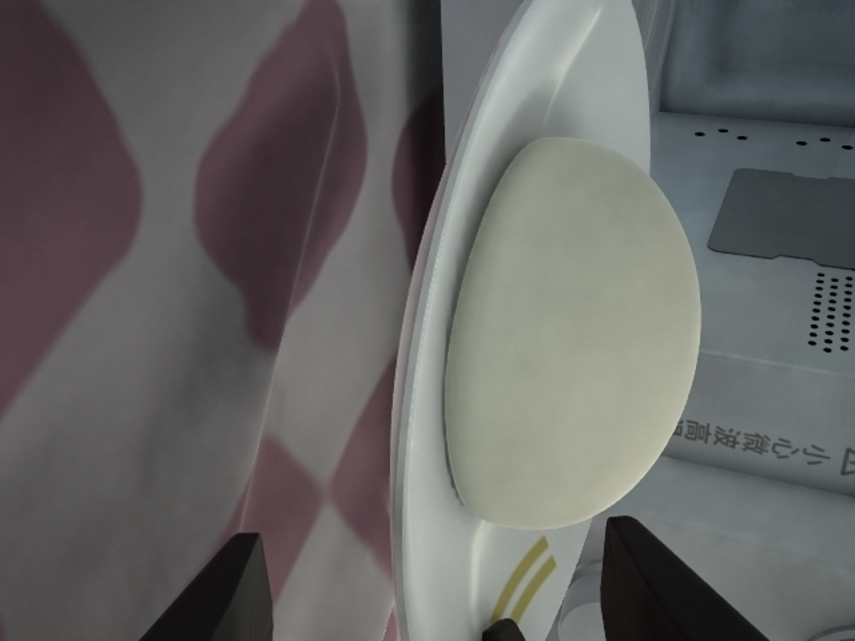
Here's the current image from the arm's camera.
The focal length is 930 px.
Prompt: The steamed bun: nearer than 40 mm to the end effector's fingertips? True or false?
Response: False

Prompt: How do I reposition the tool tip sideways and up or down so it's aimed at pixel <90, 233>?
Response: 67 mm to the left and 0 mm up

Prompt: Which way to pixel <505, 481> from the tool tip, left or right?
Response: Right

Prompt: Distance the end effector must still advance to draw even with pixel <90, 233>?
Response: About 93 mm

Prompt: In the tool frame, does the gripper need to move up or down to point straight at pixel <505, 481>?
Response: Down

